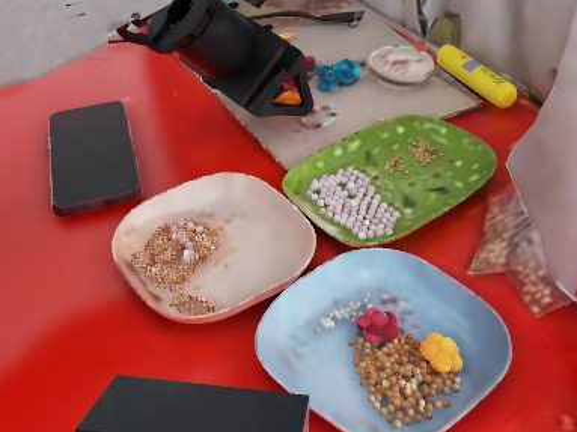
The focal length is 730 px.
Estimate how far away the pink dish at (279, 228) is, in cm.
54.1
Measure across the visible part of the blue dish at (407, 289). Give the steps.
Real size ≈ 12.9 cm
Edges: (299, 278), (468, 410)
Size in pixels = √((468 - 299)² + (410 - 278)²) = 214 px
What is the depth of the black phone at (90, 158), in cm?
63.6
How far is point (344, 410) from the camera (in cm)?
42.5
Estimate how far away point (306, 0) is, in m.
0.91
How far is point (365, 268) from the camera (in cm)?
50.2
